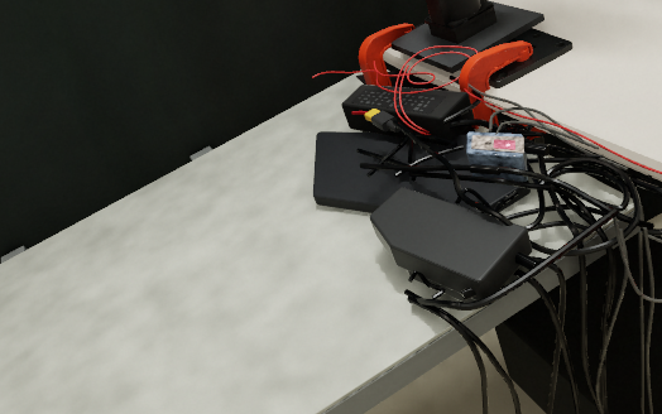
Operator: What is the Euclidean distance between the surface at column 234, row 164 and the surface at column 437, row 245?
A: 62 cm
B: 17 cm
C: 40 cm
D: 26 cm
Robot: C
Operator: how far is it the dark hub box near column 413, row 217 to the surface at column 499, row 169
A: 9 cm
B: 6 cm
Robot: A
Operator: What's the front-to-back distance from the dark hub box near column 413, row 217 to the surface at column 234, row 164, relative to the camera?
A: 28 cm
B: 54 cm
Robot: A
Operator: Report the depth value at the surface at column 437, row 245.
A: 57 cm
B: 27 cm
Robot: A
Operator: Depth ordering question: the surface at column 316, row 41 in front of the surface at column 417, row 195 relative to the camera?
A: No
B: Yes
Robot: A
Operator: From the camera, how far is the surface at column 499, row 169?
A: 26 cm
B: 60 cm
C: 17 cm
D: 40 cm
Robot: B
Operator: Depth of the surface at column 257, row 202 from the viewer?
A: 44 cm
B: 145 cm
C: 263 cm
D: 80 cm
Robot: D
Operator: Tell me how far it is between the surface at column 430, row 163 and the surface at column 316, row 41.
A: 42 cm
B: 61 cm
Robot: A
